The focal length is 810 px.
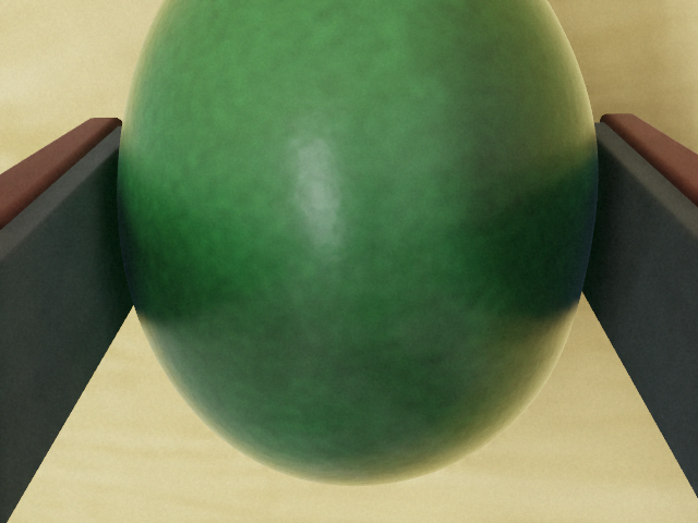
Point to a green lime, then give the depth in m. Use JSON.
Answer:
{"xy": [308, 175], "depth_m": 0.071}

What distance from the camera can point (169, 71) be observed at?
77 mm

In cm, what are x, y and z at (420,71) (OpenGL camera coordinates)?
(0.6, 1.7, -7.1)

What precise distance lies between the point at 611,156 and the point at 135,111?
51 millimetres

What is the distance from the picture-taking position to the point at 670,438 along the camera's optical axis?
0.072m

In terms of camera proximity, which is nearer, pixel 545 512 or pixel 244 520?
pixel 545 512

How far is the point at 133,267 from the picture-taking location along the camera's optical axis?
0.086 m

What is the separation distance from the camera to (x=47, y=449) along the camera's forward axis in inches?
2.85

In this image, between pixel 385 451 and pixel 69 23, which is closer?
pixel 385 451

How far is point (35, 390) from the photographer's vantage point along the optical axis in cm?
7.0

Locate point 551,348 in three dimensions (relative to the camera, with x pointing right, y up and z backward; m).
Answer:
(0.022, -0.009, -0.087)

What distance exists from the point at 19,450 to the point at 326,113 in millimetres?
38

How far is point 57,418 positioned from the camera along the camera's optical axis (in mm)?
75

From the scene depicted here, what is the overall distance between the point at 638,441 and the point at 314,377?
12.0 centimetres

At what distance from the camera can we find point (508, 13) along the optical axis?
7.6cm

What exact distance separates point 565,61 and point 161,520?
0.214 m

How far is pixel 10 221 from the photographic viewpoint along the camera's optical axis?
0.072 metres

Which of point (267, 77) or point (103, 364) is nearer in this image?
point (267, 77)
